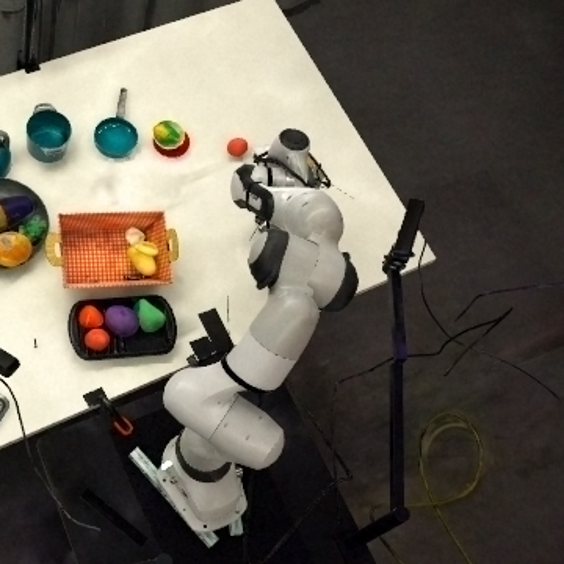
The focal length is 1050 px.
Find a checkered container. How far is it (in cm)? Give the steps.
Location: (82, 253)
Opposite edges: (45, 249), (178, 249)
Apparent size = 178 − 45 = 133 px
Actual size ≈ 31.5 cm
Depth = focal length × actual size / apparent size = 1050 × 31.5 / 133 = 248.7 cm
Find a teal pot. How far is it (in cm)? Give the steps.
Location: (47, 148)
Opposite edges: (26, 133), (72, 133)
Apparent size = 72 − 26 = 46 px
Actual size ≈ 11.8 cm
Depth = focal length × actual size / apparent size = 1050 × 11.8 / 46 = 269.3 cm
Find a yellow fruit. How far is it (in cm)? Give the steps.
Location: (140, 260)
Opposite edges: (125, 236), (156, 267)
Apparent size = √((156 − 125)² + (267 − 236)²) = 44 px
Actual size ≈ 10.9 cm
Depth = focal length × actual size / apparent size = 1050 × 10.9 / 44 = 260.1 cm
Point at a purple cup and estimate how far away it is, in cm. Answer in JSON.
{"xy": [16, 210], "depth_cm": 251.5}
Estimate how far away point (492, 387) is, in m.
3.450
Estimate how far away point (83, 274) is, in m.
2.511
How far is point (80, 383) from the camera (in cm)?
243.2
